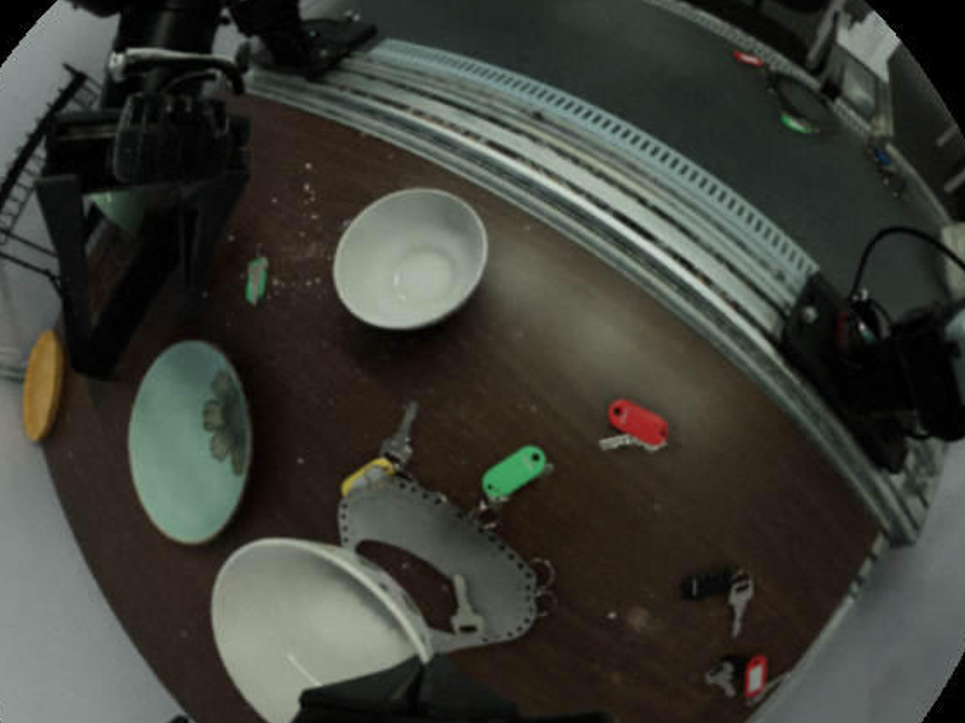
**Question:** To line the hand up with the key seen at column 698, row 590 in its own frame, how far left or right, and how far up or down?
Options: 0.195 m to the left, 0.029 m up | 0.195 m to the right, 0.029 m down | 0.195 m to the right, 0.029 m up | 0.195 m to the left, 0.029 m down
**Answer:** 0.195 m to the right, 0.029 m down

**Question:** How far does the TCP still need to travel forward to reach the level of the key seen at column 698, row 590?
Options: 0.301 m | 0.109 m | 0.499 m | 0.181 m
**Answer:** 0.109 m

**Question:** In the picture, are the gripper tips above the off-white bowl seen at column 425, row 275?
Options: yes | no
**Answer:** no

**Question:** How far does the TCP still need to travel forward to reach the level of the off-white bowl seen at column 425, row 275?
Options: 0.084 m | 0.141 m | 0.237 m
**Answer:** 0.141 m

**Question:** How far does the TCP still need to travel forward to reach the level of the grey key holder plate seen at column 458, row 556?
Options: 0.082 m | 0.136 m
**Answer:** 0.136 m

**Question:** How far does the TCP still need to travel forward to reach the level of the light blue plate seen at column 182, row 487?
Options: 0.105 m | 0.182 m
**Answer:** 0.182 m

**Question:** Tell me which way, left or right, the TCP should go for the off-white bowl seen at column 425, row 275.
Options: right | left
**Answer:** left

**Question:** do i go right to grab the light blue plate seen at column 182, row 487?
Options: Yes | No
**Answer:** No

